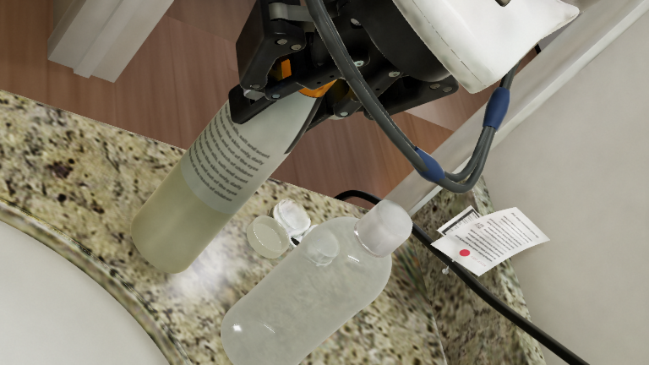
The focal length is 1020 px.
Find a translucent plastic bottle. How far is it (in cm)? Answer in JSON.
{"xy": [315, 291], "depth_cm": 62.8}
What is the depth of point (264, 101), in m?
0.57
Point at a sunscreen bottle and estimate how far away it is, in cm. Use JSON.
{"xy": [171, 247], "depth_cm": 65.6}
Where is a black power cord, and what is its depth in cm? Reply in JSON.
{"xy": [483, 291], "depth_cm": 72.2}
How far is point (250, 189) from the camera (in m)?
0.62
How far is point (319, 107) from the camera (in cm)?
60.4
